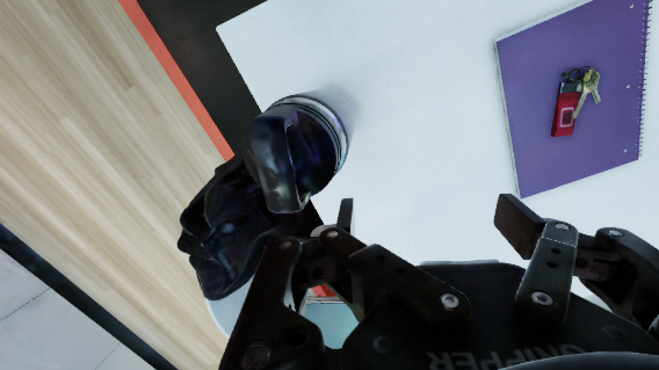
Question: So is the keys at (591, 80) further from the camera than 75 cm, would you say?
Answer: no

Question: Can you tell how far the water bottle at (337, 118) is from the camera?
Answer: The depth is 24.1 cm.

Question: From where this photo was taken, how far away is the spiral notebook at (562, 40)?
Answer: Depth: 32.8 cm.

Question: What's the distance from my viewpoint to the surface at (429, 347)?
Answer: About 5.9 cm.

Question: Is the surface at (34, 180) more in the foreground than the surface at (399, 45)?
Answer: no

